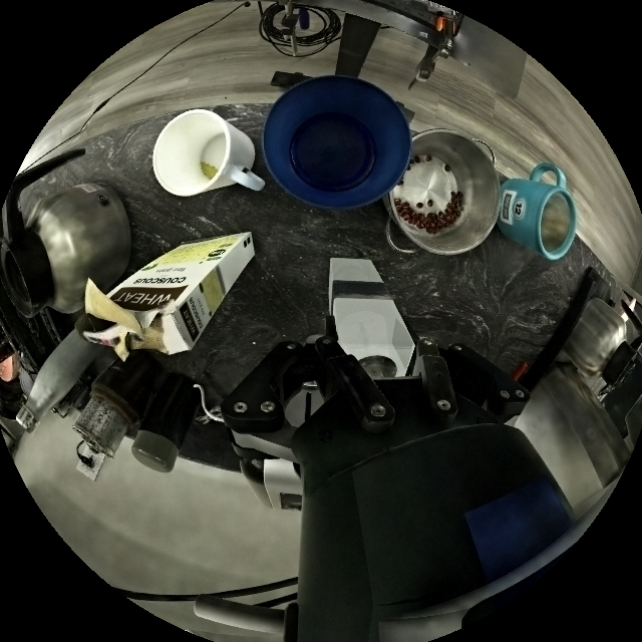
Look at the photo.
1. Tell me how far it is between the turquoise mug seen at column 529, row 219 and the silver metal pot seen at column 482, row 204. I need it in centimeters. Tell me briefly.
Roughly 5.5 centimeters.
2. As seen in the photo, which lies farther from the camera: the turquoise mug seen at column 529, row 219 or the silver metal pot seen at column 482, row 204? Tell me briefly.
Probably the silver metal pot.
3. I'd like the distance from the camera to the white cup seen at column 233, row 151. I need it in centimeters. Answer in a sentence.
The white cup seen at column 233, row 151 sits about 13.4 centimeters away.
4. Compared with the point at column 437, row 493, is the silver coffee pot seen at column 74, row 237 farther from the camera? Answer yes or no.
yes
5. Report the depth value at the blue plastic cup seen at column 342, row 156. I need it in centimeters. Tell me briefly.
Somewhere near 14.9 centimeters.
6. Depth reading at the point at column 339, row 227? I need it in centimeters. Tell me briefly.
Maybe 24.0 centimeters.
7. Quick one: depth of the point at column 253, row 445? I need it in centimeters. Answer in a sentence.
The point at column 253, row 445 sits about 7.7 centimeters away.
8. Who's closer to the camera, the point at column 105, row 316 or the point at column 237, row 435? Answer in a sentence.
It's the point at column 237, row 435.
